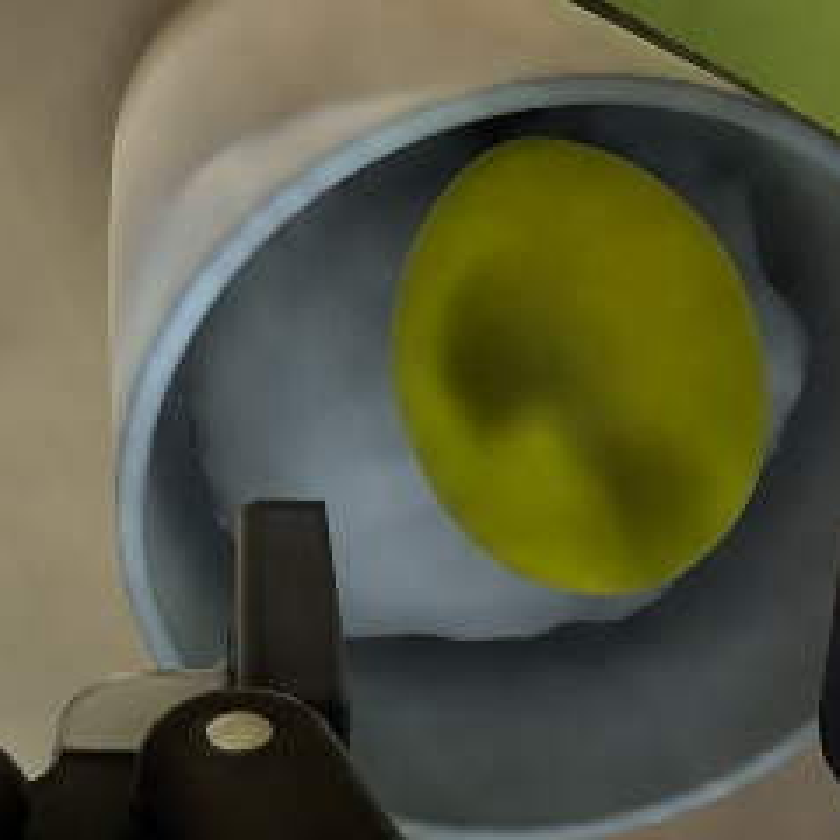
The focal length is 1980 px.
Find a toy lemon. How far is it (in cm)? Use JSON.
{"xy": [519, 316], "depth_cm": 19.0}
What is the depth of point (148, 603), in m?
0.208
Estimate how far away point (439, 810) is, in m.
0.225
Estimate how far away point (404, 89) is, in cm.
19.8
